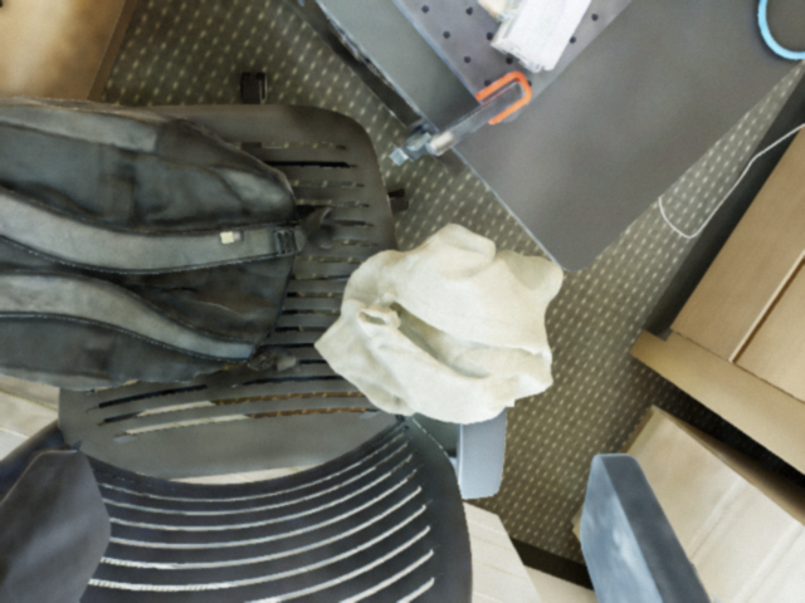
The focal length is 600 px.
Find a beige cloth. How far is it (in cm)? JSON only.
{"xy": [479, 310], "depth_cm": 57.8}
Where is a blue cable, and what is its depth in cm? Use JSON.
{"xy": [784, 52], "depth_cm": 53.5}
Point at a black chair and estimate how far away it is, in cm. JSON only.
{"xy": [205, 456], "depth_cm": 85.4}
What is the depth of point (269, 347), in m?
0.78
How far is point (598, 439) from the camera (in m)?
1.49
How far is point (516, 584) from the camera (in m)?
1.10
